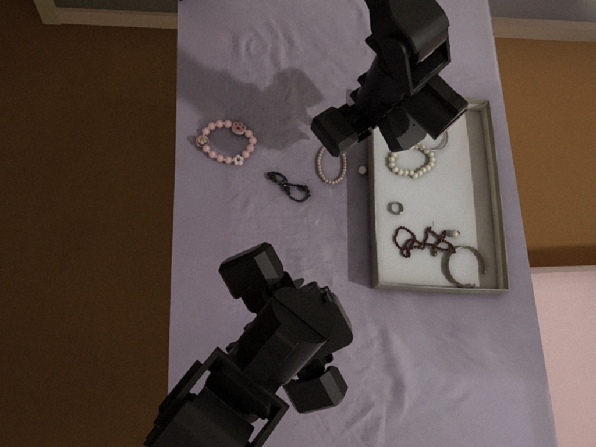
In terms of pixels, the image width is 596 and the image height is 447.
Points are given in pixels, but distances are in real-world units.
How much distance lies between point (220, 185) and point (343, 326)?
417 mm

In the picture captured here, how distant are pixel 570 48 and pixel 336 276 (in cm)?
170.2

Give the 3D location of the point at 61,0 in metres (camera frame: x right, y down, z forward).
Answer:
(-0.714, -0.674, 1.666)

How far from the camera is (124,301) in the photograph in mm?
1529

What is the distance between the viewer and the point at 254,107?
0.920 metres

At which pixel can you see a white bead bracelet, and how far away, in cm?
(406, 171), 91.8 cm

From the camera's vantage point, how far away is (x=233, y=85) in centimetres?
92.6

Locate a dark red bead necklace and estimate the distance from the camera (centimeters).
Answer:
(434, 254), 88.8 centimeters

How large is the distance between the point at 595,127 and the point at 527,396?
1457 mm

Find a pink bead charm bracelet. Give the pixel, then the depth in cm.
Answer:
(212, 154), 86.9 cm

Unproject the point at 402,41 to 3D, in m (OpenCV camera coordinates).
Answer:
(0.115, -0.201, 0.607)

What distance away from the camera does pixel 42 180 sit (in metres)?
1.590

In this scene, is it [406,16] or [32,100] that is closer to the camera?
[406,16]

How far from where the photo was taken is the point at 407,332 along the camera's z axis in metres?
0.850

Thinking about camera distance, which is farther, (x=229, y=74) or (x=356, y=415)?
(x=229, y=74)

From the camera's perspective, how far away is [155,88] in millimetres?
1732

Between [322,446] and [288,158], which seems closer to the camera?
[322,446]

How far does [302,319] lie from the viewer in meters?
0.440

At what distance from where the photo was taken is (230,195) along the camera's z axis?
2.848 ft

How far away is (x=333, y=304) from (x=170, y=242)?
3.784 ft

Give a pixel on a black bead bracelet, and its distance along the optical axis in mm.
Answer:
[272, 176], 878 mm
